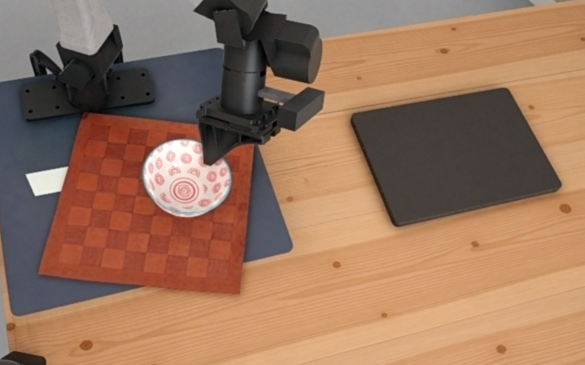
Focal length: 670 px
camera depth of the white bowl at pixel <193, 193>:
94.2 cm
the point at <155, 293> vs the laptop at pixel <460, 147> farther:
the laptop at pixel <460, 147>
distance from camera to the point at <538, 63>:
124.7 cm
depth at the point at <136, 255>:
93.7 cm
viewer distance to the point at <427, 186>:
105.3 cm
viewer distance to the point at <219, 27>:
77.5 cm
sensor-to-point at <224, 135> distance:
90.2 cm
